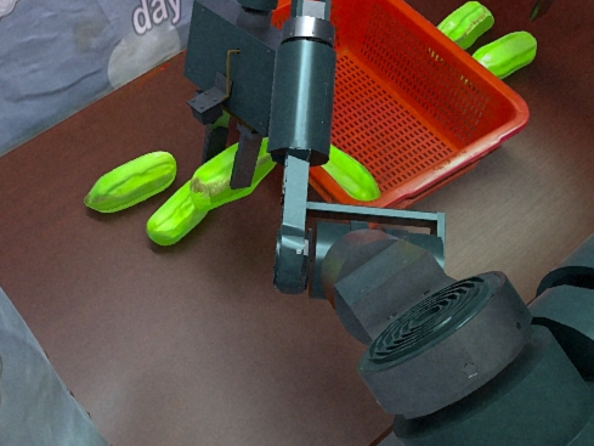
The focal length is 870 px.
- camera depth of the green bitter melon at (x=112, y=186): 103 centimeters
- the red plastic basket at (x=355, y=10) camera distance: 118 centimeters
- measured depth of point (x=561, y=390): 34 centimeters
- the green bitter melon at (x=112, y=186) distance from point (x=480, y=327): 76 centimeters
- far object point (x=426, y=195) vs point (x=399, y=278): point (x=426, y=195)
- 3D distance between the red plastic basket at (x=355, y=10) and point (x=426, y=195): 29 centimeters
